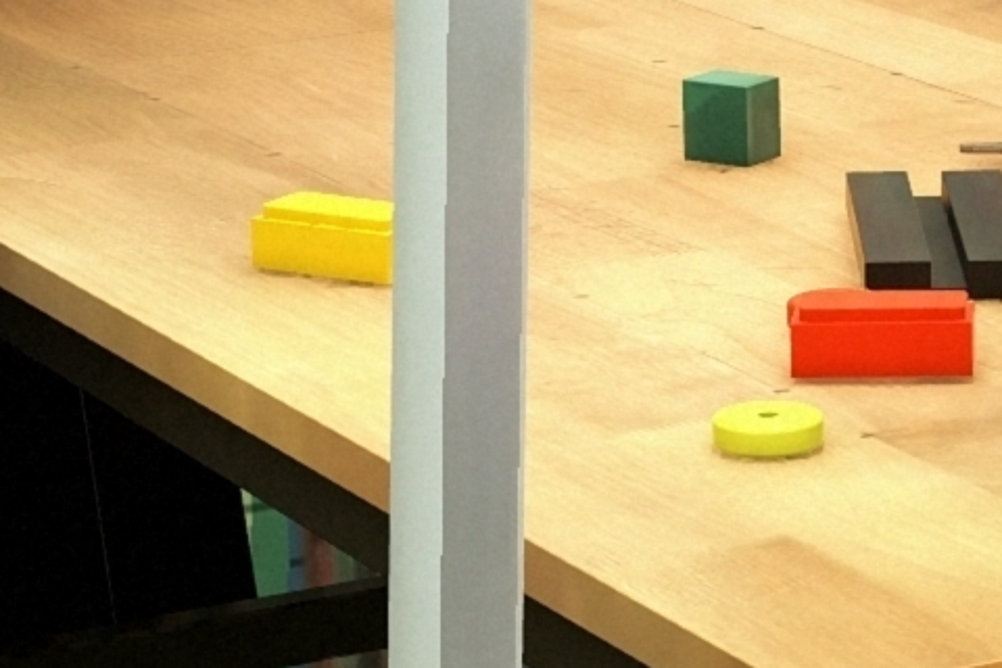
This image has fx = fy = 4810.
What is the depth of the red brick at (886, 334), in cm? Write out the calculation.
Real size ≈ 6.5 cm
Edge pixels: (789, 334), (974, 334)
Size in the image = 974 − 789 = 185 px
Depth = focal length × real size ÷ size in the image = 4810 × 6.5 ÷ 185 = 169.0 cm
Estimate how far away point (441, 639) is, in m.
1.195
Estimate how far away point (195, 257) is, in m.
1.860
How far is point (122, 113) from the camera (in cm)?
212.3
